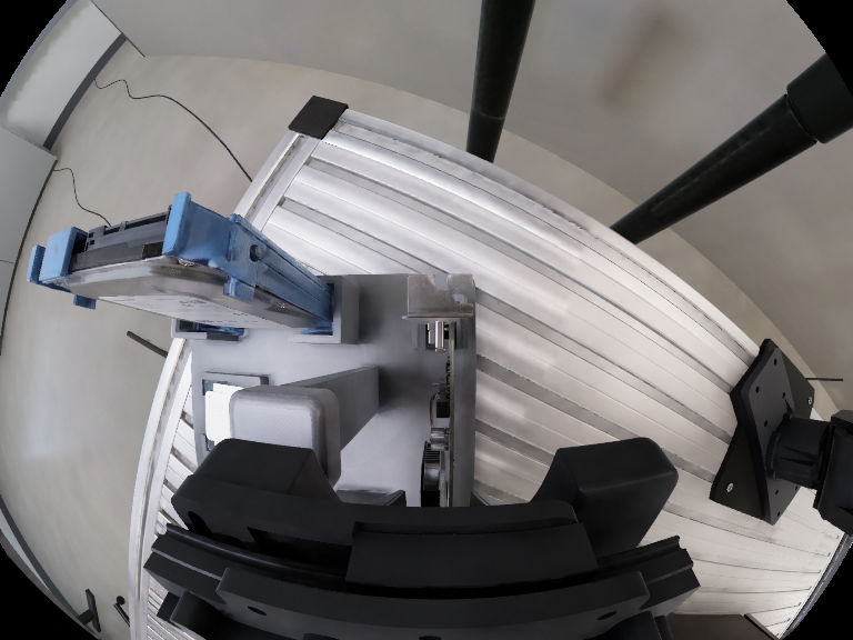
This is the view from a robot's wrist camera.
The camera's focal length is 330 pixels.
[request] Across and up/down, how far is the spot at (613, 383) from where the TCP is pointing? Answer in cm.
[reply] 13.0 to the right, 1.2 up
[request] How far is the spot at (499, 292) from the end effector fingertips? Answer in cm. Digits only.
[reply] 13.7
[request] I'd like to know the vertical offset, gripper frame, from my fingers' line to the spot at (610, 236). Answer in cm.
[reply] 11.4 up
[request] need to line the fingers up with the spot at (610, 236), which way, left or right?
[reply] right
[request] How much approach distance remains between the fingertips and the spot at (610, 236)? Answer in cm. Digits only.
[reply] 13.1
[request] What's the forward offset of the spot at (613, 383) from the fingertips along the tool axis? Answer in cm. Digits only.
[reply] 8.4
